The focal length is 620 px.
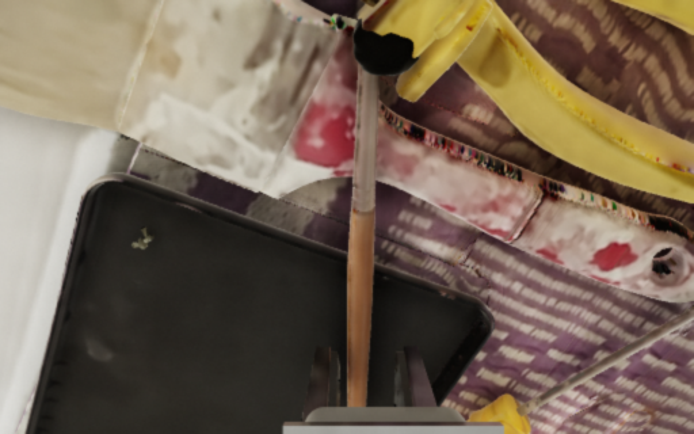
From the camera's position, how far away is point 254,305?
0.187 meters

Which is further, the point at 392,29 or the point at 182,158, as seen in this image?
the point at 182,158

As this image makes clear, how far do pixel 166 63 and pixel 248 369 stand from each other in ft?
0.342

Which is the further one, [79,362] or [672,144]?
[79,362]

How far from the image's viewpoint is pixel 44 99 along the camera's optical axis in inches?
5.66

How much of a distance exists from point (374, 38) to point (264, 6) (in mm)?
28

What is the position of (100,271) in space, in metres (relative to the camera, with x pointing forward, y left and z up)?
(0.180, 0.072, -0.016)

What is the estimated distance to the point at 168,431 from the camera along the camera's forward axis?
0.708 feet

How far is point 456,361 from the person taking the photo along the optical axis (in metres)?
0.196

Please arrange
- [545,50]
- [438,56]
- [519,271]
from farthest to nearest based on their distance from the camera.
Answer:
[519,271] > [545,50] > [438,56]

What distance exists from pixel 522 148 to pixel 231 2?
8.2 cm

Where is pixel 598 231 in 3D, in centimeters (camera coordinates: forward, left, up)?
(16.4, -6.7, -0.4)

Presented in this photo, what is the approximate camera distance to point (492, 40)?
121 millimetres

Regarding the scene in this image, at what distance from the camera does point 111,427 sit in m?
0.215

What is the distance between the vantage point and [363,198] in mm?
153

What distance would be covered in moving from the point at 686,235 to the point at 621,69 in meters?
0.050

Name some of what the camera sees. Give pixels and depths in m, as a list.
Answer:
- brown handled thin brush [362,221]: 0.157 m
- yellow handled pliers [507,61]: 0.123 m
- yellow screwdriver [510,419]: 0.197 m

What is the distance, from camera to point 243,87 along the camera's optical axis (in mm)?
143
